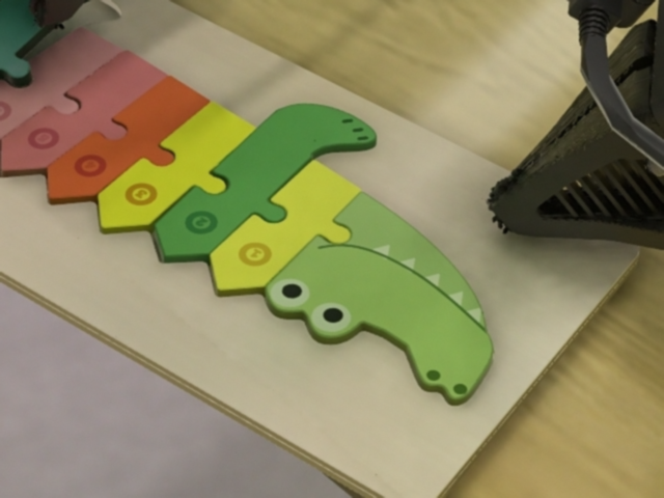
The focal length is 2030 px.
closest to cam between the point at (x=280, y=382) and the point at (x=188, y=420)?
The nearer to the camera, of the point at (x=280, y=382) and the point at (x=188, y=420), is the point at (x=280, y=382).
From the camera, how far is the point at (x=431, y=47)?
The picture puts the point at (x=431, y=47) at a depth of 72.3 cm.
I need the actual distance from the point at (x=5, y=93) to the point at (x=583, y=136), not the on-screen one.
The point at (x=583, y=136) lies at a distance from the point at (x=5, y=93) of about 20.5 cm.
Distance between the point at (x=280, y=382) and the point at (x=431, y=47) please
The distance separating the point at (x=280, y=382) and the point at (x=431, y=47) is roughly 17.0 cm.
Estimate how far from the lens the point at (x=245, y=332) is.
Measured from the camera, the point at (x=245, y=332) is 61.8 cm away.
